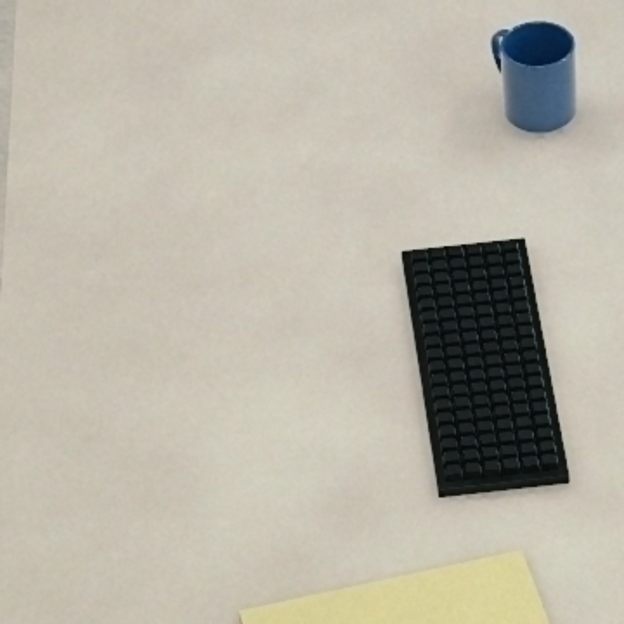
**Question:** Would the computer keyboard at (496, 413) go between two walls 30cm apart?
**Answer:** yes

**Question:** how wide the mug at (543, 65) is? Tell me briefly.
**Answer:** Something like 8cm.

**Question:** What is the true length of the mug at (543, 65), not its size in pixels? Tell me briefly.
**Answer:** Roughly 12cm.

